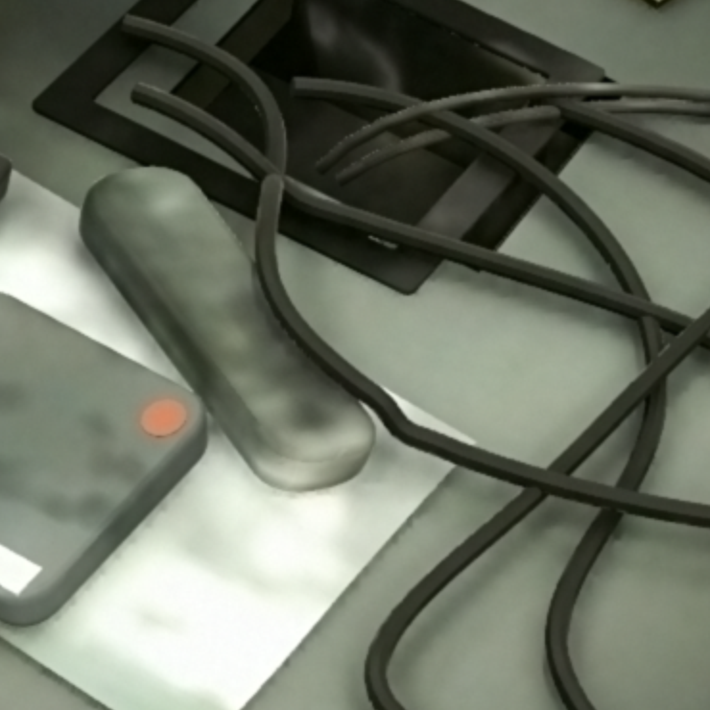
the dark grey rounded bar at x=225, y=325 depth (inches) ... 41
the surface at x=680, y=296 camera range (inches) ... 43
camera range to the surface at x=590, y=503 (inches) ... 40
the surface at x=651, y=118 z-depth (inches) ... 45
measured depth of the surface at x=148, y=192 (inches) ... 42
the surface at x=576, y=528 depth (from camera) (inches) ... 40
